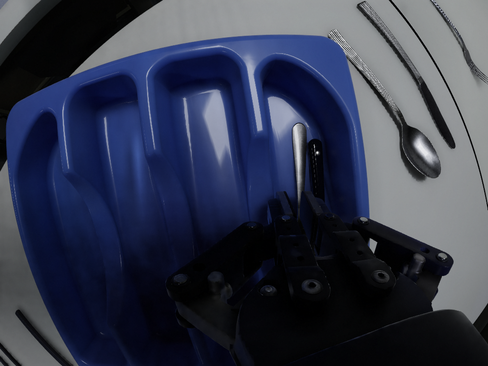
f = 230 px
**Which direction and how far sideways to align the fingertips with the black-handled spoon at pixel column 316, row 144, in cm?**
2.2 to the right

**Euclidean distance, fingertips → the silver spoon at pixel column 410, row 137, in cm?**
15.7

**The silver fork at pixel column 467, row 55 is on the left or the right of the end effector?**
right

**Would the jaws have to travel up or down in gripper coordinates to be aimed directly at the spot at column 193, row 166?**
up

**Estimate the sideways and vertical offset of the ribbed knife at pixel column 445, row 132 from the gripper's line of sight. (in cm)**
20.8 to the right; 5.9 up

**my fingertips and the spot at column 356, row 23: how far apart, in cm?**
20.4

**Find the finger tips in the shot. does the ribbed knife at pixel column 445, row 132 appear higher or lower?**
higher

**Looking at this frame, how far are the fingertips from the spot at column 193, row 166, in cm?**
8.2

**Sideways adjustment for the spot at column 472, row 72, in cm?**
31.8 to the right

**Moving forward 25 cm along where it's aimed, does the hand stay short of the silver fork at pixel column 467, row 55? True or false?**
false

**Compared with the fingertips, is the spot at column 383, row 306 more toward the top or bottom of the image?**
bottom

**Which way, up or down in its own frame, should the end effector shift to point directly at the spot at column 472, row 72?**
up

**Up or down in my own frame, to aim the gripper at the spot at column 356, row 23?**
up

